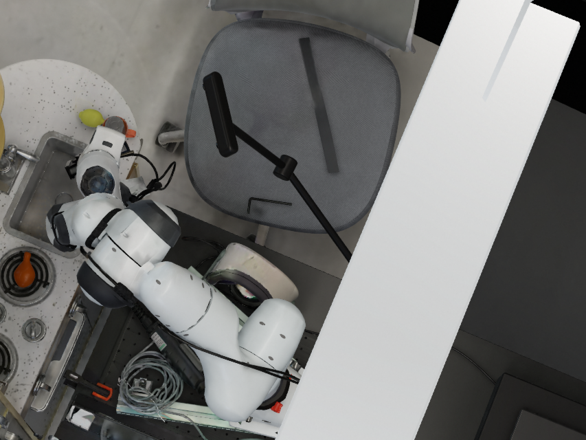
The spot at column 91, row 18 and the yellow lemon at column 92, row 115: which of them is farther from the lens? The spot at column 91, row 18.
How far does the headset at column 247, row 269 sit from the yellow lemon at column 92, row 115? A rough figure will do. Don't use digits. Fifty-nine centimetres.
camera to the tap lever at column 31, row 159 distance pls
A rough figure will do. Don't use digits. Four hundred thirty-five centimetres.
The spot at column 510, row 238 is how far from the camera? A rough figure will do. Don't use digits. Four hundred ninety-five centimetres.
How far is the spot at column 132, row 268 from me, looking through this camera? A rough figure will do. Don't use digits. Three hundred sixty centimetres.
The headset at column 247, row 269 — depth? A rough figure will do. Don't use digits. Four hundred three centimetres.
